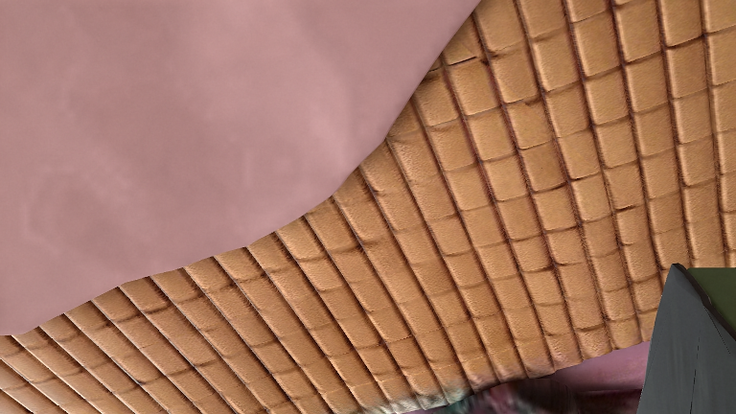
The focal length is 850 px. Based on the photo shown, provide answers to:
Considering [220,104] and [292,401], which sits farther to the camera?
[292,401]

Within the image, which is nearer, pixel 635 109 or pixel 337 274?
pixel 635 109

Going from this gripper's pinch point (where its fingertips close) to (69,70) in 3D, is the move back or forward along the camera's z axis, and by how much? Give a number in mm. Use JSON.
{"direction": "forward", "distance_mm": 323}

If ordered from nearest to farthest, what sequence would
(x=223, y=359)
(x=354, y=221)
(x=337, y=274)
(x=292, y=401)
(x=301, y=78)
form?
(x=301, y=78), (x=354, y=221), (x=337, y=274), (x=223, y=359), (x=292, y=401)

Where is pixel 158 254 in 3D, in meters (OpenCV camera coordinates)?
(-0.122, 0.028, 0.497)

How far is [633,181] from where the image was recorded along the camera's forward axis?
1.663 feet

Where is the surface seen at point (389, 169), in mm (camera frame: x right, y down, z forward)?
(12, -22, 488)

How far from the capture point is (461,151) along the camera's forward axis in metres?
0.481

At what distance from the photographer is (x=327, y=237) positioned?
0.526m

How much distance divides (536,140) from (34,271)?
0.978ft

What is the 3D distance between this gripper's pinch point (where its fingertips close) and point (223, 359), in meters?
0.533

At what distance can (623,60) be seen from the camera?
442 millimetres

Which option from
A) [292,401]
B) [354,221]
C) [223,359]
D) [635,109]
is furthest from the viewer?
[292,401]

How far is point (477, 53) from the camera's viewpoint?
1.415 feet

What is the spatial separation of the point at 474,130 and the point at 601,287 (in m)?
0.174

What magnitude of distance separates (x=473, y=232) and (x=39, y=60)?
268 millimetres

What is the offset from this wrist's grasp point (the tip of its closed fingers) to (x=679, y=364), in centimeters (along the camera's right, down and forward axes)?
(3.7, 0.1, -1.5)

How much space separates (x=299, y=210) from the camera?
0.483 m

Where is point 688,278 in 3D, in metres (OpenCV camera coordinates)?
(0.028, 0.006, 0.075)

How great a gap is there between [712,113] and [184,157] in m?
0.292

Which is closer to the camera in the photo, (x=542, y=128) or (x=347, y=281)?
(x=542, y=128)

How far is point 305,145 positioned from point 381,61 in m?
0.067

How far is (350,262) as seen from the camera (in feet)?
1.781

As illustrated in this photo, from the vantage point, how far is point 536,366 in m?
0.637

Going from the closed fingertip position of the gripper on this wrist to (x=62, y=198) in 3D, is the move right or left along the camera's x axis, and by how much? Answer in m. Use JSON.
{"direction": "left", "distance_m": 0.157}

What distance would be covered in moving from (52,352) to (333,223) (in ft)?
0.721

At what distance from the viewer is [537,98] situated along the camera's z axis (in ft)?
1.494
